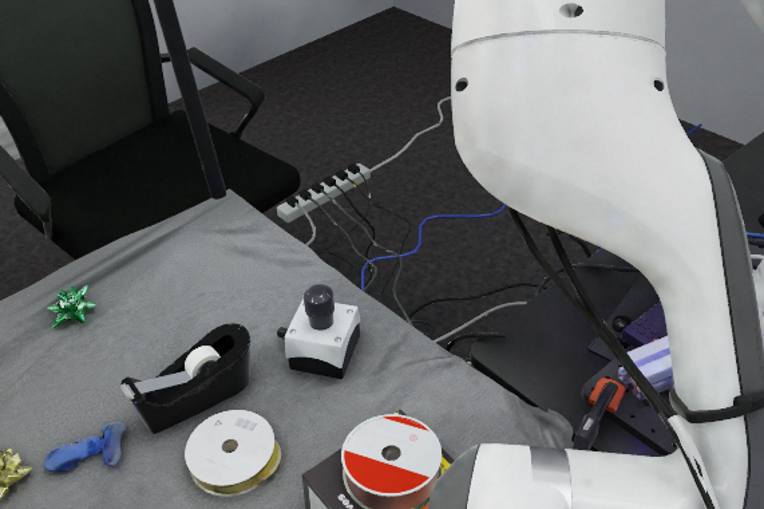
how wide would u say the white ribbon spool at <224, 431> is
In inches, please. Just the number.
3.9
What would you say the width of the emergency stop box at <316, 350> is (inches)? Just the number.
3.5
Q: distance between the black tape dispenser at <189, 395> and the emergency stop box at <316, 350> (inches)? Just the number.
6.2
